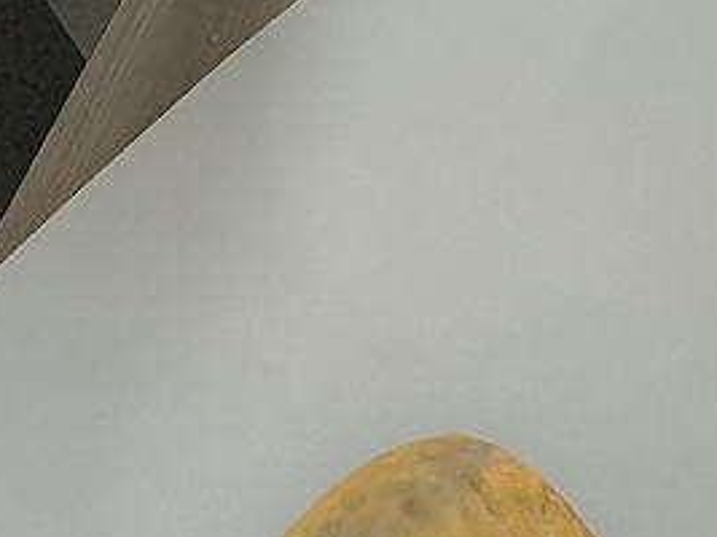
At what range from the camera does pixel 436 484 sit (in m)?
0.160

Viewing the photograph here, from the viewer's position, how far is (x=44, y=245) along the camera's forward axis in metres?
0.290

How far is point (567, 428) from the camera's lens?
23.4cm

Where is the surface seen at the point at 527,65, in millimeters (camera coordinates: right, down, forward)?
(94, -104, 323)

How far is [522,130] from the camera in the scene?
0.997 feet

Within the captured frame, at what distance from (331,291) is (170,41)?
0.194 meters

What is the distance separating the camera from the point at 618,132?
11.82 inches

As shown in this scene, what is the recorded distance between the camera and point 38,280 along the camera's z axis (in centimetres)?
28.3

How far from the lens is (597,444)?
0.229m

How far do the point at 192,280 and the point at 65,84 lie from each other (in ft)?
1.684

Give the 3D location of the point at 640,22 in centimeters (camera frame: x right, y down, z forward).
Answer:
(16.0, -13.2, 33.2)

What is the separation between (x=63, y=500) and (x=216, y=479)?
0.061 metres

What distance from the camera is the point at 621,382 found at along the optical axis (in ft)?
0.789

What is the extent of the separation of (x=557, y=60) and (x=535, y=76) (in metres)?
0.017

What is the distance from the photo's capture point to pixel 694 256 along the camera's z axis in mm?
265

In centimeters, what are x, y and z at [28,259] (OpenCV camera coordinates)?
(-14.7, 0.0, 28.8)
